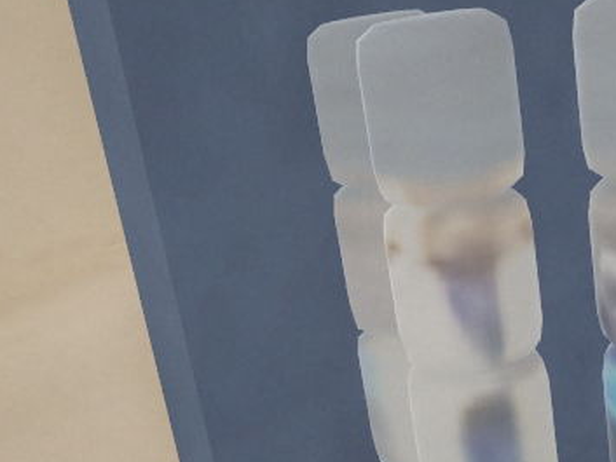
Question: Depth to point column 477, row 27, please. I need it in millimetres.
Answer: 314mm

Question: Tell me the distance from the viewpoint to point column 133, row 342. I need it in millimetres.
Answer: 391mm

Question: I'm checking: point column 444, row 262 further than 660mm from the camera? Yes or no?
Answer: No

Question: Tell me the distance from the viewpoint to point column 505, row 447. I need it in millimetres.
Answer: 345mm

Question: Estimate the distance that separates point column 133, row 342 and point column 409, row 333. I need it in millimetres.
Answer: 110mm

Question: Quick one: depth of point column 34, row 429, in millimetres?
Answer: 363mm

